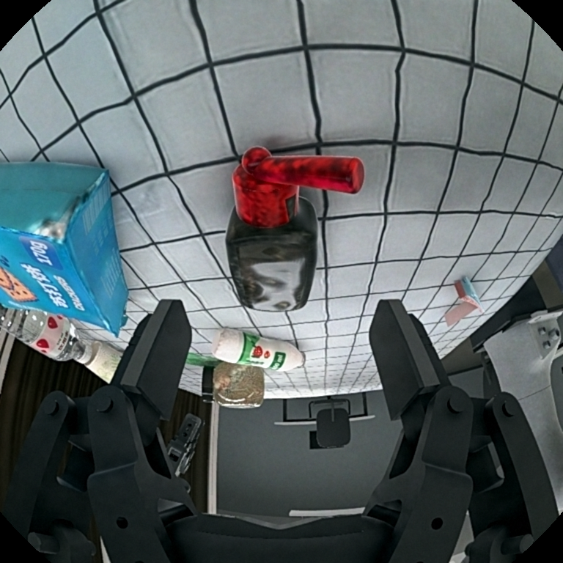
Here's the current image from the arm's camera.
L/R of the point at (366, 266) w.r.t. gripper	right
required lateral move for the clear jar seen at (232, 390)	left
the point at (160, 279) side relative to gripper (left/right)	left
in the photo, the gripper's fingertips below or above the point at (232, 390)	above
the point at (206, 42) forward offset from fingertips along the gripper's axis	42 mm
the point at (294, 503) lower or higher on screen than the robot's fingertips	lower
